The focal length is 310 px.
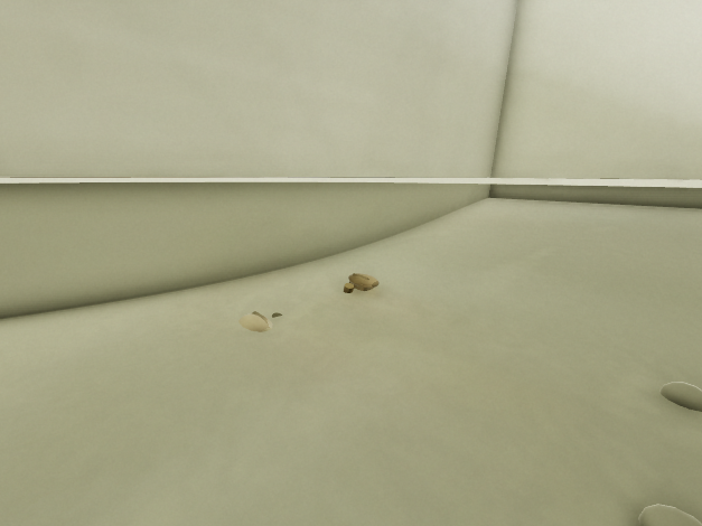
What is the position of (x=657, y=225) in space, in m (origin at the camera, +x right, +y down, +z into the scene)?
(0.143, -0.018, 0.162)

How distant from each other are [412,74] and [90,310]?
0.516 feet

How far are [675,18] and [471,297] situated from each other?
0.622ft

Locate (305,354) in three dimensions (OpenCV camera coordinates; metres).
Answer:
(-0.010, 0.019, 0.065)

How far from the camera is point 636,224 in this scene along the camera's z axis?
0.544 ft

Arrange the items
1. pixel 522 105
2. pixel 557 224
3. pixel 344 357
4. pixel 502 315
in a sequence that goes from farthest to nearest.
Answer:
pixel 522 105, pixel 557 224, pixel 502 315, pixel 344 357

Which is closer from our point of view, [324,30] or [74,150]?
[74,150]

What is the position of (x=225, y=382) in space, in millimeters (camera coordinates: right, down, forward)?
(-23, 21, 53)

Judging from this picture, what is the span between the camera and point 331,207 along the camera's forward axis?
137mm

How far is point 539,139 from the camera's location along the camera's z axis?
0.699ft

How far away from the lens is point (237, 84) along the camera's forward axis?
3.58 inches

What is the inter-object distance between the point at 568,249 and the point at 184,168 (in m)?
0.151

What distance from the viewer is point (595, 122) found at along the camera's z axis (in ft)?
0.637

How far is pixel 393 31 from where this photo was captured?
0.134m

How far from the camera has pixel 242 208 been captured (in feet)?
0.348

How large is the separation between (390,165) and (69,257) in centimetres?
12.7

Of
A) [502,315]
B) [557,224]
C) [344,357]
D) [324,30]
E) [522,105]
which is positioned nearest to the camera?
[344,357]

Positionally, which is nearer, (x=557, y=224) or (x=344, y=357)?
(x=344, y=357)

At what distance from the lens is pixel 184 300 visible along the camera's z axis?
0.087 meters

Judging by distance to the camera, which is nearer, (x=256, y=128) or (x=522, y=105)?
(x=256, y=128)

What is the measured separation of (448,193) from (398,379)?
0.172 meters

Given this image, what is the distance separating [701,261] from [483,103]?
0.443 ft

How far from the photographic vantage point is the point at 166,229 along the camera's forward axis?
8.9 centimetres
